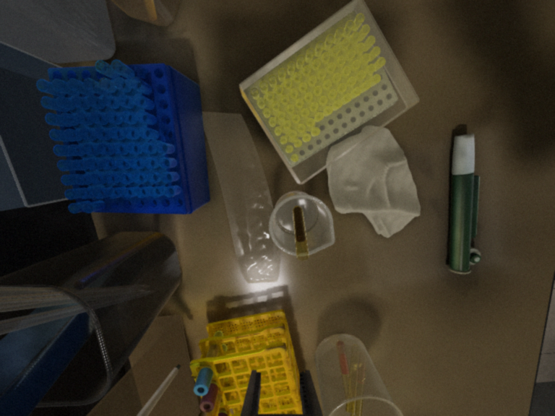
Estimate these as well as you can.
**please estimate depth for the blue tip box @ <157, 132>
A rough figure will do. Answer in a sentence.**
I'd estimate 20 cm.

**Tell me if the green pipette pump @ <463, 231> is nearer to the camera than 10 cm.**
no

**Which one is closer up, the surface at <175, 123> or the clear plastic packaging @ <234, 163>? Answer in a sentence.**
The surface at <175, 123> is closest.

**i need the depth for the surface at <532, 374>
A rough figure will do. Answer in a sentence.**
The surface at <532, 374> sits about 34 cm away.

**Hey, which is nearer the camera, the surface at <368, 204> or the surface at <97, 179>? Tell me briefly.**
The surface at <97, 179>.

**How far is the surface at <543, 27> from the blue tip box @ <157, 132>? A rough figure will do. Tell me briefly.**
Around 41 cm, point to point.

